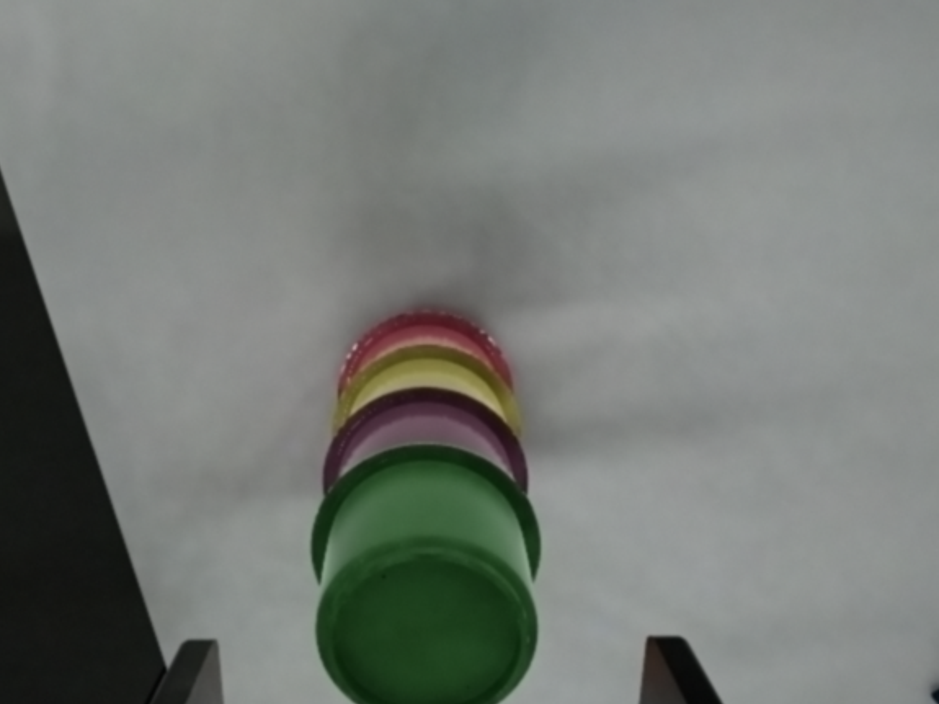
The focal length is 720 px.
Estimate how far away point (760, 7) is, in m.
0.25
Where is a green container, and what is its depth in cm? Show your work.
Pixel: (451, 652)
Endpoints: (320, 584), (532, 584)
Span in pixels = 532 - 320 = 212 px
Real span ≈ 4.1 cm
Depth = focal length × real span / span in pixels = 720 × 4.1 / 212 = 13.9 cm
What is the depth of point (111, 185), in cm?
26.6
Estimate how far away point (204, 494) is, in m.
0.30
